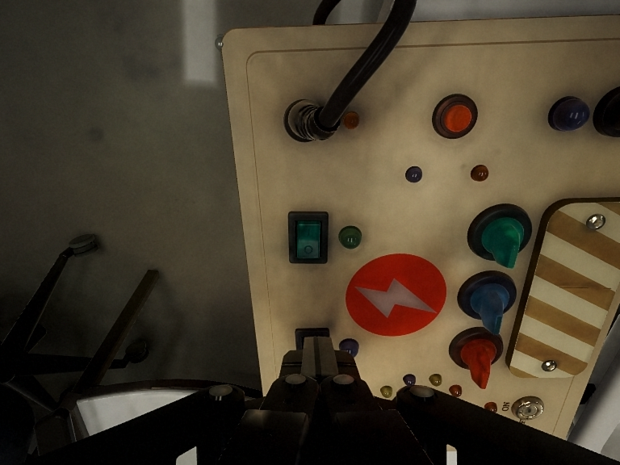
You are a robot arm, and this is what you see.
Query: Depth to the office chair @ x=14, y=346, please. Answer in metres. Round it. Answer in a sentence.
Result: The z-distance from the camera to the office chair @ x=14, y=346 is 0.96 m.
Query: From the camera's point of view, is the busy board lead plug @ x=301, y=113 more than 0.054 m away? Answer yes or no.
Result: Yes
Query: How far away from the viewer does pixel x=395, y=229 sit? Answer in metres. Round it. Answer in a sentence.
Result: Pixel x=395, y=229 lies at roughly 0.14 m from the camera.
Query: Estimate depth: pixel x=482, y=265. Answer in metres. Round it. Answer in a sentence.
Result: The distance from the camera to pixel x=482, y=265 is 0.14 m.
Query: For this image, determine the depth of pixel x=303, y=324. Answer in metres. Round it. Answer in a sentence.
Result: The camera is separated from pixel x=303, y=324 by 0.16 m.
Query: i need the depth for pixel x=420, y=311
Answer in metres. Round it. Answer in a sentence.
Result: Pixel x=420, y=311 lies at roughly 0.15 m from the camera.
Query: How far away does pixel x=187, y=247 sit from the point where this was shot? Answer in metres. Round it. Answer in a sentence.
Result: The distance from the camera to pixel x=187, y=247 is 1.01 m.
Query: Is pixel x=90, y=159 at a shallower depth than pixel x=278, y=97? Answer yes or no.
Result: No
